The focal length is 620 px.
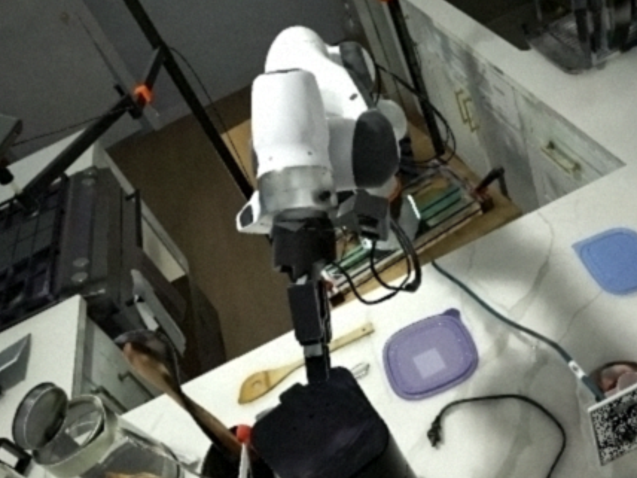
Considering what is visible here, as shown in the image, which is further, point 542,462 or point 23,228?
point 23,228

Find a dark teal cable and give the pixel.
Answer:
(576, 368)

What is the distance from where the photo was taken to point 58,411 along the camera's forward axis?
41.72 inches

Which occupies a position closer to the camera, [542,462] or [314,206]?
[314,206]

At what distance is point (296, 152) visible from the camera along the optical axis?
0.682m

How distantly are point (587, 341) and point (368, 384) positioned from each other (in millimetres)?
398

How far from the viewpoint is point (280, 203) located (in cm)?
67.1

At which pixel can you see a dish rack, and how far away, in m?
[585,37], 1.602 m

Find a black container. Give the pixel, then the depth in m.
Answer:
(326, 437), 0.711 m

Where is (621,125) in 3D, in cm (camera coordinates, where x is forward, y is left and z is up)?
(139.3, -70.8, 26.5)

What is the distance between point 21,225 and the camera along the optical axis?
7.052 feet

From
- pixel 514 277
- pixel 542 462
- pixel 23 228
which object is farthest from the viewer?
pixel 23 228

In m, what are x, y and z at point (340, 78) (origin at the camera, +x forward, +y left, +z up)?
(0.904, -0.033, 0.234)

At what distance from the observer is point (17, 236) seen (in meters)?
2.104

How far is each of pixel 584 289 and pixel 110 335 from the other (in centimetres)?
135.4

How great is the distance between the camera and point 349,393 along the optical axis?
70.2cm

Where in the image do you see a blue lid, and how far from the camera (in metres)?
(622, 250), 1.126 metres

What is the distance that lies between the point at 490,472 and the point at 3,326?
141.2cm

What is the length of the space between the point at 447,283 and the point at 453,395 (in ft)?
0.868

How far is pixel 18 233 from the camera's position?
2116 millimetres

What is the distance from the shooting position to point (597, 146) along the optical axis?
1.393 metres
